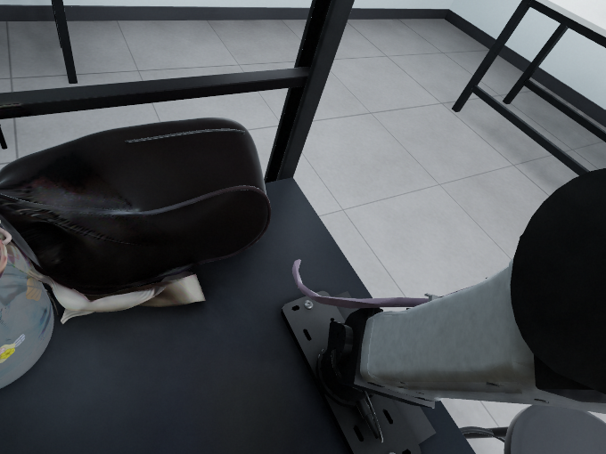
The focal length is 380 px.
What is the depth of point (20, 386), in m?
0.377
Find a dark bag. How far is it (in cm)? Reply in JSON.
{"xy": [175, 212], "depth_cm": 42.5}
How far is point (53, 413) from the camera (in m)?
0.367
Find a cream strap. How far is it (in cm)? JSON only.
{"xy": [186, 287], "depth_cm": 45.8}
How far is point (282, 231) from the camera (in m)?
0.571
